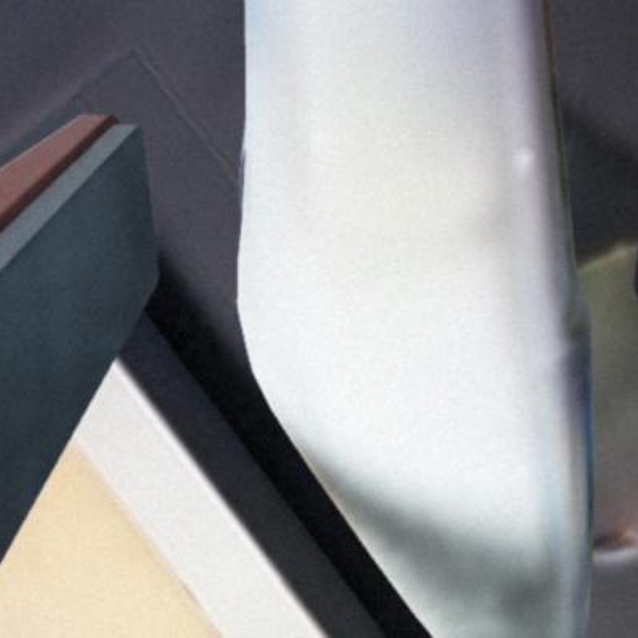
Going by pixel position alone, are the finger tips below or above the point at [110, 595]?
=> The finger tips appear above the point at [110, 595] in the photo.
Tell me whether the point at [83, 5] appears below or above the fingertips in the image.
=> In the image, the point at [83, 5] is above the fingertips.
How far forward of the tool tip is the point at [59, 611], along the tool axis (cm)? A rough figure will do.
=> The along-axis distance from the fingertips to the point at [59, 611] works out to 6 cm.
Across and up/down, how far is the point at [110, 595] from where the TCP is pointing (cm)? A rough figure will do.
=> To line the gripper up with the point at [110, 595], it should move 7 cm left and 12 cm down.
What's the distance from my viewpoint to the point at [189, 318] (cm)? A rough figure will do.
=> The distance from the camera to the point at [189, 318] is 25 cm.
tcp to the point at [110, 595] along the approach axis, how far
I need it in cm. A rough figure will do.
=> For the fingertips to be even with the point at [110, 595], the arm must advance 6 cm.
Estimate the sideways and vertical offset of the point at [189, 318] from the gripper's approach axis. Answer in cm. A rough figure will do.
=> To center the point at [189, 318] on the tool axis, the gripper moves 6 cm left and 8 cm down.
